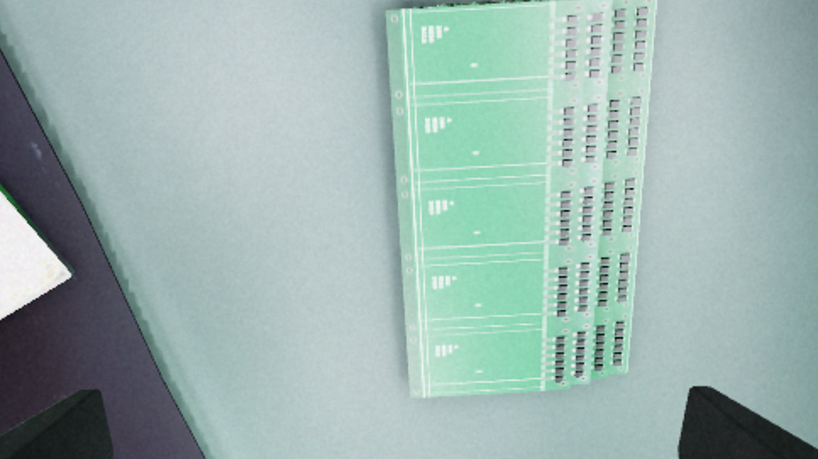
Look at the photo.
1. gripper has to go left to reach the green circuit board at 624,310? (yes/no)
No.
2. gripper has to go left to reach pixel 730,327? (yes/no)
No.
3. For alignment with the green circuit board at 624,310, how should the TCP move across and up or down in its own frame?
11.1 cm right; 12.5 cm down.
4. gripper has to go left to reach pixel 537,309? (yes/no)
No.
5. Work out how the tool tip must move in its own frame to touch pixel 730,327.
16.8 cm right; 13.9 cm down; 21.1 cm forward.
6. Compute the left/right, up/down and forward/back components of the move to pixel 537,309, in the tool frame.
6.6 cm right; 11.7 cm down; 19.6 cm forward.
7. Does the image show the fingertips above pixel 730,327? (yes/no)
No.
